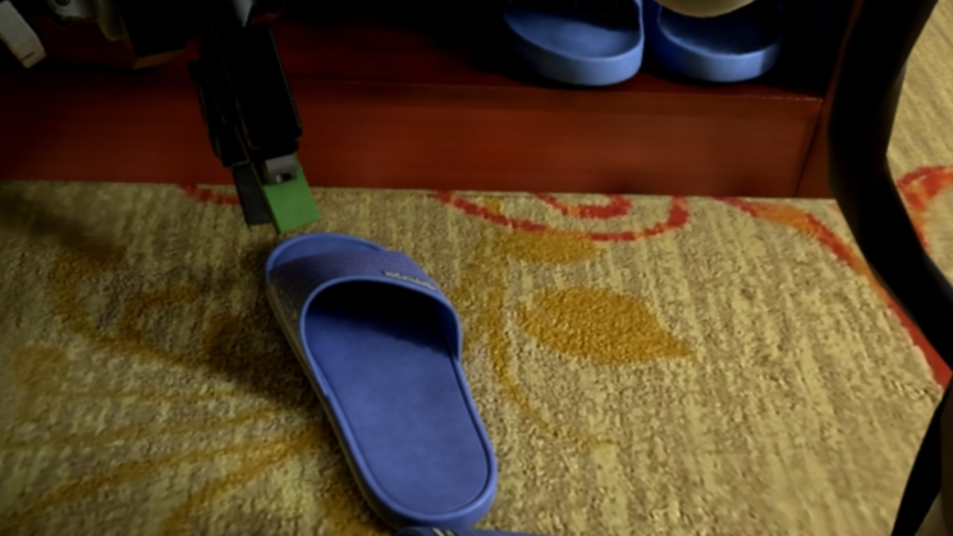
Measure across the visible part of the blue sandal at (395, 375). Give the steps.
True size ≈ 9.1 cm
Edge pixels: (325, 409), (461, 343)
Size in the image = √((461 - 325)² + (409 - 343)²) = 151 px
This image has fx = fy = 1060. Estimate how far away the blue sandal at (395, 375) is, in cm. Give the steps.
Depth = focal length × true size / size in the image = 1060 × 9.1 / 151 = 63.9 cm
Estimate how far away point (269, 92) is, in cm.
53.4
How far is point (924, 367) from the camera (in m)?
0.71
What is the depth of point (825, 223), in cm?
81.8
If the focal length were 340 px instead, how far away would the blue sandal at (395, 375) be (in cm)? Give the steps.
Depth = focal length × true size / size in the image = 340 × 9.1 / 151 = 20.5 cm
